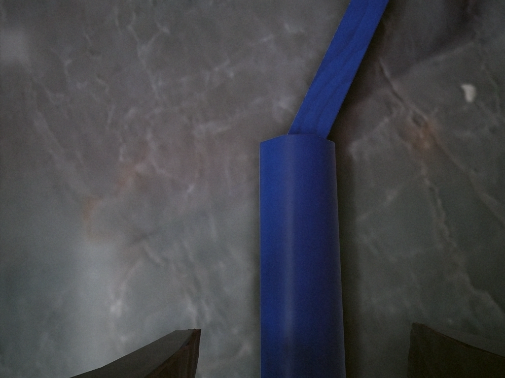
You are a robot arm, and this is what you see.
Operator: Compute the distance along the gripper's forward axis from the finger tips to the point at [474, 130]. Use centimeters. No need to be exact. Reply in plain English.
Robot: 5cm from the fingertips.
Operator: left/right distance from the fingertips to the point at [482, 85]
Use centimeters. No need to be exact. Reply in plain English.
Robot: 6cm right or so.
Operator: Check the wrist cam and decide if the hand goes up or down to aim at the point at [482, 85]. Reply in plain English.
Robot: I'd say up.
